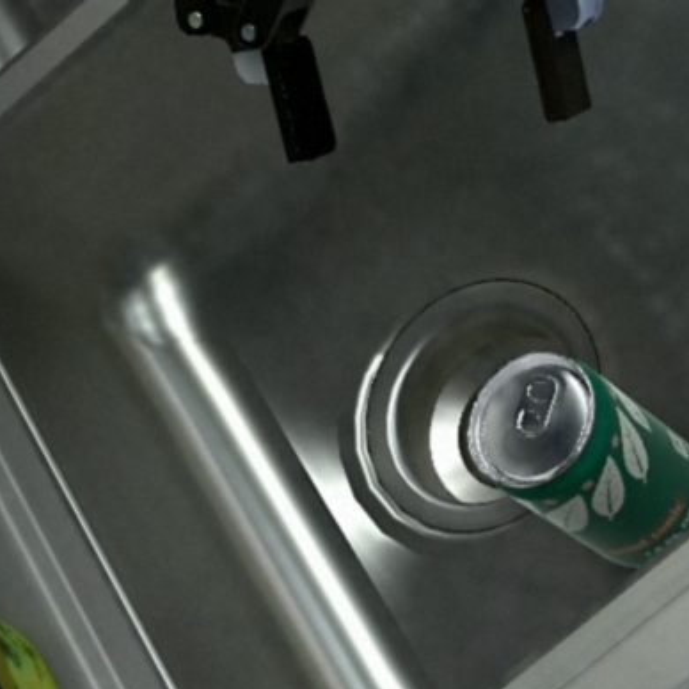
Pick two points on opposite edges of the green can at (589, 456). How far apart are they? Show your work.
Actual size ≈ 5.6 cm
Opposite edges: (543, 518), (631, 400)
Apparent size = √((631 − 543)² + (518 − 400)²) = 147 px
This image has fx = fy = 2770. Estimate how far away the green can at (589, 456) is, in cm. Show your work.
Depth = focal length × actual size / apparent size = 2770 × 5.6 / 147 = 105.5 cm
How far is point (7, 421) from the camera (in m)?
1.121
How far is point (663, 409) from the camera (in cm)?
113.8
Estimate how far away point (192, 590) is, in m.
1.125
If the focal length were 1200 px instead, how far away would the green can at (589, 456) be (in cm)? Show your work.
Depth = focal length × actual size / apparent size = 1200 × 5.6 / 147 = 45.7 cm
